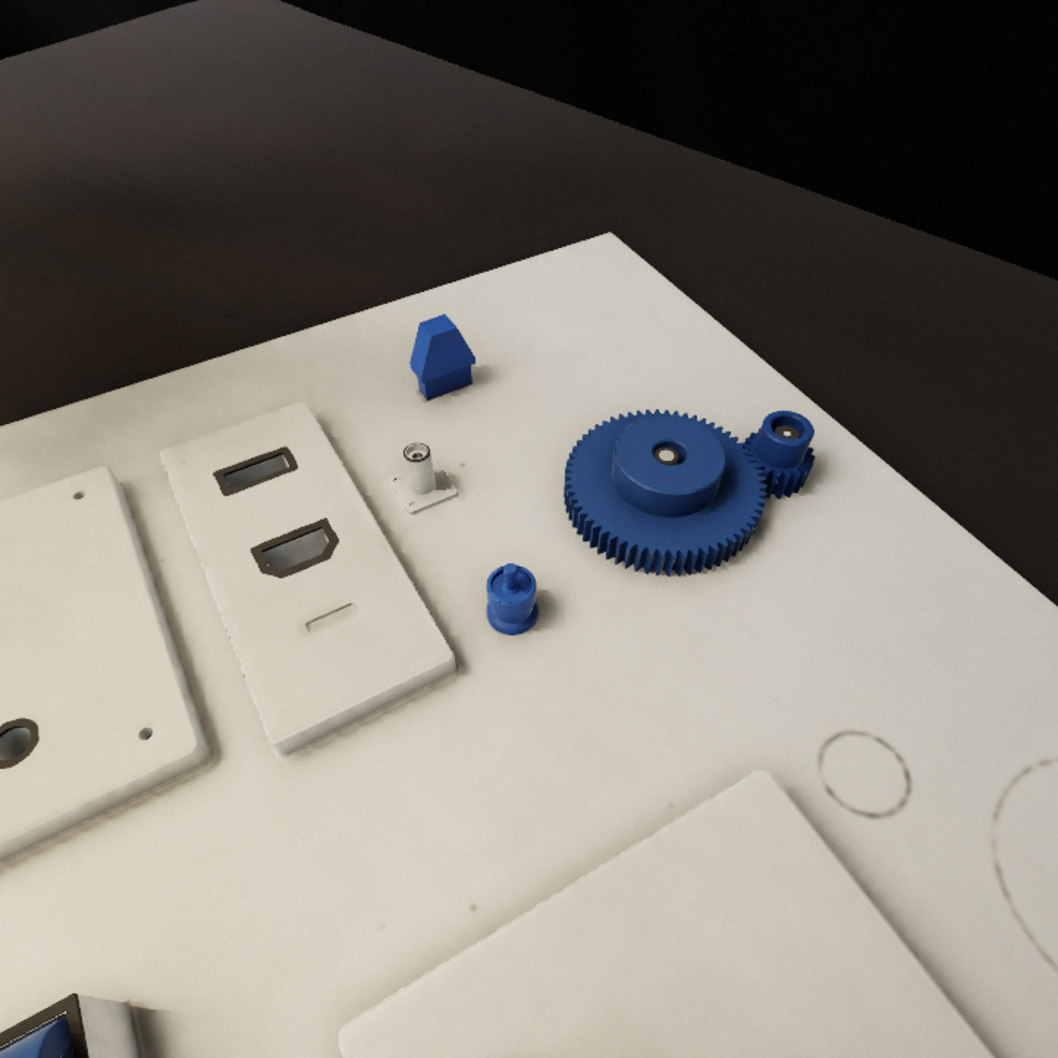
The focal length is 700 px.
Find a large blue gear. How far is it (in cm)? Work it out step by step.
Pixel: (640, 498)
Edges: (565, 479), (764, 507)
Apparent size = √((764 − 565)² + (507 − 479)²) = 201 px
Physical size ≈ 6.1 cm
Distance = focal length × physical size ÷ apparent size = 700 × 6.1 ÷ 201 = 21.2 cm
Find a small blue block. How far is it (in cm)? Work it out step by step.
Pixel: (438, 342)
Edges: (425, 320), (453, 390)
Apparent size = √((453 − 425)² + (390 − 320)²) = 75 px
Physical size ≈ 2.7 cm
Distance = focal length × physical size ÷ apparent size = 700 × 2.7 ÷ 75 = 25.2 cm
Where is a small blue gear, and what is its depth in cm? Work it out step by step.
Pixel: (779, 455)
Edges: (766, 415), (802, 486)
Apparent size = √((802 − 766)² + (486 − 415)²) = 80 px
Physical size ≈ 2.6 cm
Distance = focal length × physical size ÷ apparent size = 700 × 2.6 ÷ 80 = 22.8 cm
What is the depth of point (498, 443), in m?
0.241
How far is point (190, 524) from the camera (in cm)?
21.0
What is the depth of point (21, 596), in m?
0.195
